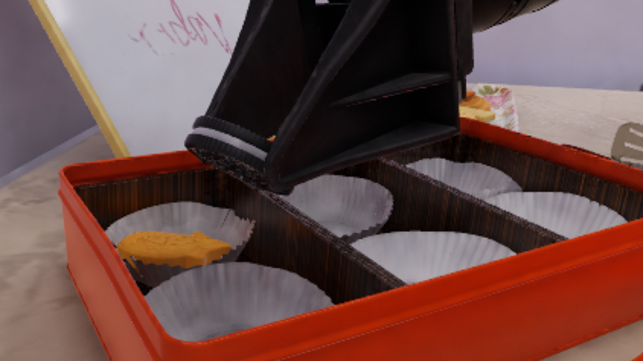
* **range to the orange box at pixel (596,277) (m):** 0.299
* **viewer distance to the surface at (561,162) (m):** 0.432
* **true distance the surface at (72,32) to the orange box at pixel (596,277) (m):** 0.361
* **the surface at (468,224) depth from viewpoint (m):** 0.356
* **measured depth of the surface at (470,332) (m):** 0.258
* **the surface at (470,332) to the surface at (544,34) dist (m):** 0.862
